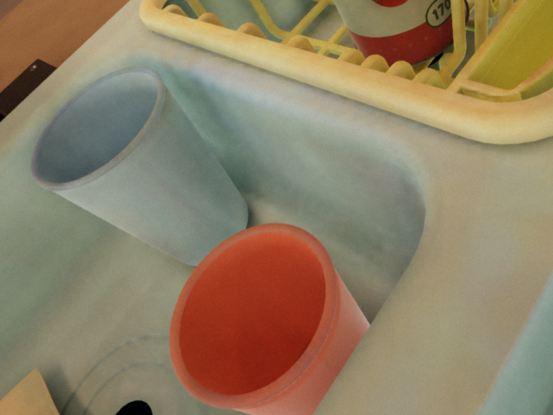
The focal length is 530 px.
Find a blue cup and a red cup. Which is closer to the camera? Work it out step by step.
Blue cup: at (120, 143), depth ≈ 19.8 cm
Red cup: at (239, 327), depth ≈ 14.2 cm
Depths: 14.2 < 19.8
Closer to the camera: red cup
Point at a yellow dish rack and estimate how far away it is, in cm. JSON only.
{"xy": [524, 90], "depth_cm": 11.1}
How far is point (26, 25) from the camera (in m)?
0.664
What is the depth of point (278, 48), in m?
0.157
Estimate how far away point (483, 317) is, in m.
0.092
